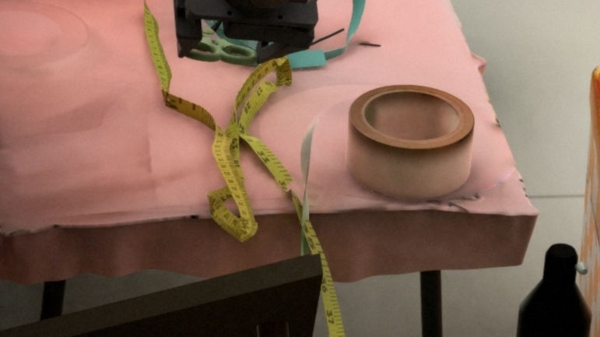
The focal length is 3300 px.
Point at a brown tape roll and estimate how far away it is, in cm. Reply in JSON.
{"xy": [414, 128], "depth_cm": 270.5}
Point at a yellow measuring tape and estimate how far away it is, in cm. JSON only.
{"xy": [247, 227], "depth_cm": 256.9}
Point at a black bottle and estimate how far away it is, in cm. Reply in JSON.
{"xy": [563, 311], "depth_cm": 266.7}
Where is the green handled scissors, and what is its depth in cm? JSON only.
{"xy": [222, 54], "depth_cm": 261.4}
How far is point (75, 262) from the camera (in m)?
2.582
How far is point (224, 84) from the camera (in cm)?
276.9
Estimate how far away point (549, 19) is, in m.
3.545
